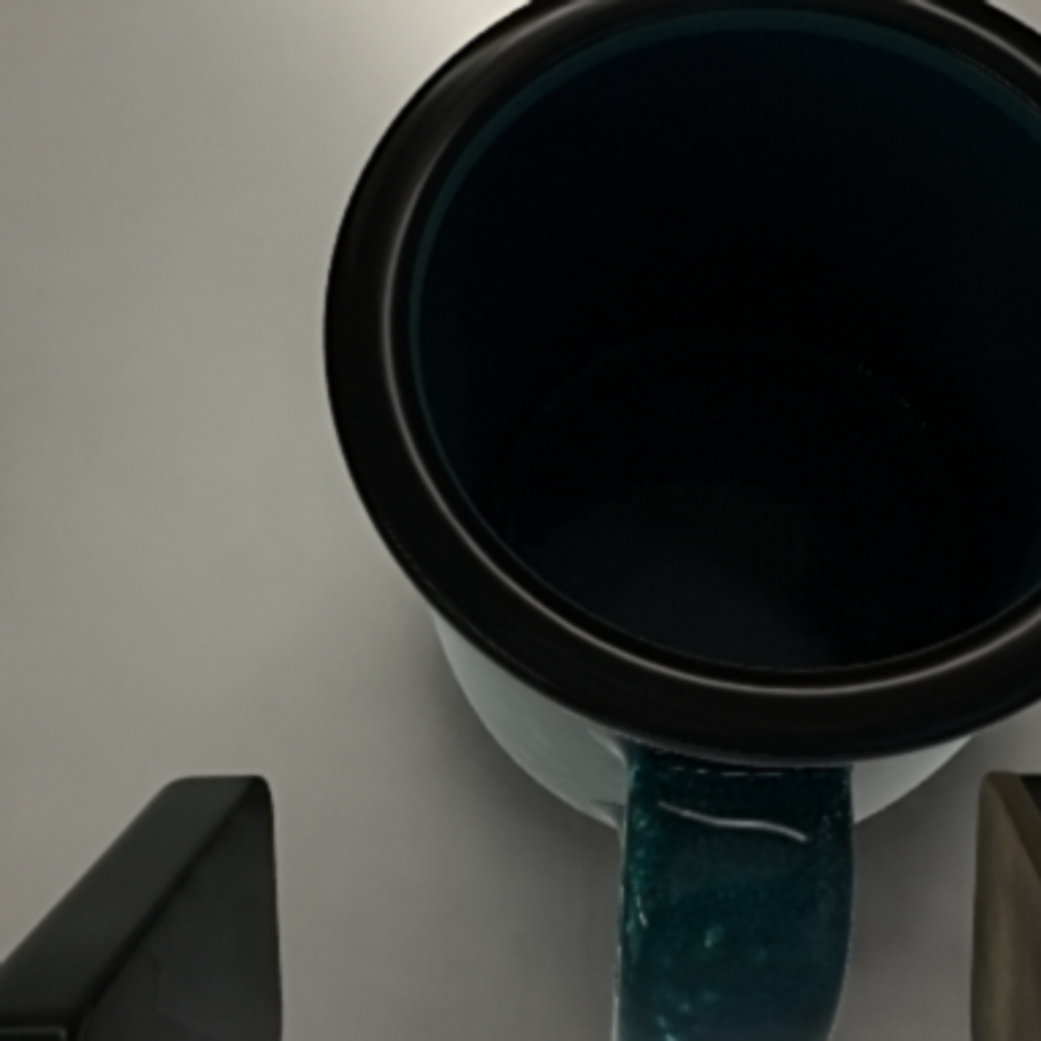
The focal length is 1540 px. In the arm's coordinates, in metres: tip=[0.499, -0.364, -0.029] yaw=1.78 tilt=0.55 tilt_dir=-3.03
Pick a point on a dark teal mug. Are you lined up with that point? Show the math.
Dark teal mug: pixel (801, 256)
Spot straight below the gripper: (619, 972)
Offset right in the picture ≈ 0.028 m
Offset up in the picture ≈ 0.111 m
Picture right, in the arm's axes = (cos(yaw), sin(yaw)) = (cos(1.78), sin(1.78)) = (-0.208, 0.978)
Picture up, in the arm's axes = (-sin(yaw), cos(yaw)) = (-0.978, -0.208)
Move = offset right × picture right + offset up × picture up = 0.028 × (-0.208, 0.978) + 0.111 × (-0.978, -0.208) = (-0.114, 0.004) m
New position = tip + move = (0.499, -0.364) + (-0.114, 0.004) = (0.385, -0.360) m
Length of the move = √((-0.114)² + 0.004²) = 0.114 m
Lined up (within 0.02 m)? 0.114 ≥ 0.02, so no
